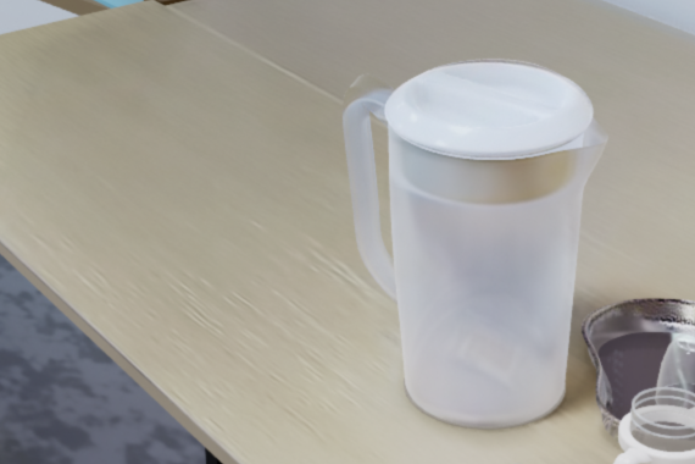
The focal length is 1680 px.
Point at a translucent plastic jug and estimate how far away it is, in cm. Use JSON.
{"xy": [483, 264], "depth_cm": 107.2}
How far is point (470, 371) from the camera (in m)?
1.11
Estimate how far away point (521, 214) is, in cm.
105.4
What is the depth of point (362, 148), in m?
1.16
